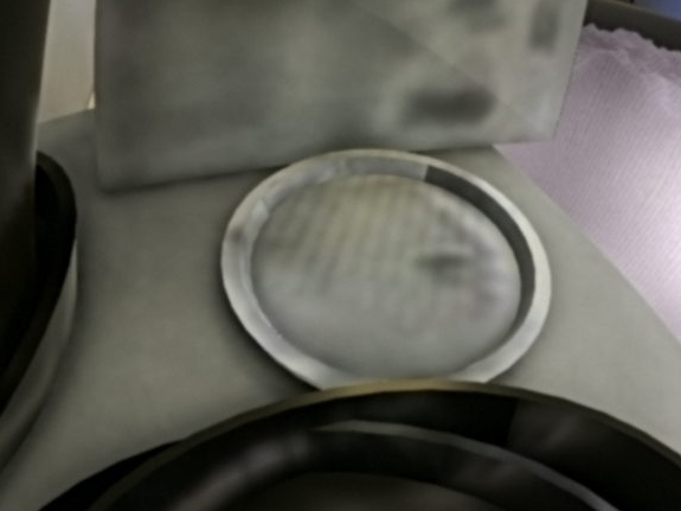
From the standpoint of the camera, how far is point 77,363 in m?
0.116

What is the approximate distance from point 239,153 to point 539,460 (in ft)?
0.542

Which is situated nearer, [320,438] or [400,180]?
[320,438]

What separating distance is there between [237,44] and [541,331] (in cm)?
15.5

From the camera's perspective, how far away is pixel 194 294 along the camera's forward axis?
140 millimetres

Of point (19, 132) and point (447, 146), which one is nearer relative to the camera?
point (19, 132)

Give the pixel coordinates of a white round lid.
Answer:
(317, 255)

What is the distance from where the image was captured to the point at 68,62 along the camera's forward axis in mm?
1021

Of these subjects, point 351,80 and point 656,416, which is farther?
point 351,80

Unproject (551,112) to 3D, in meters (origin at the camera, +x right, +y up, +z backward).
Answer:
(0.123, 0.082, -0.209)

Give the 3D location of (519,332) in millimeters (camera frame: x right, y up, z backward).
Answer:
(56, -25, -121)

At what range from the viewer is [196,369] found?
12.0 centimetres

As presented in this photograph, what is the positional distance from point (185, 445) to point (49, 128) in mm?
249

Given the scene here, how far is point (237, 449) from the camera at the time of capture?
3.12 inches

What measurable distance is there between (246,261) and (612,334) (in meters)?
0.140

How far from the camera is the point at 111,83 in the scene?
0.447 feet

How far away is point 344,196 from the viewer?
17.5cm

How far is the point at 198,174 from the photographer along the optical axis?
18.3cm
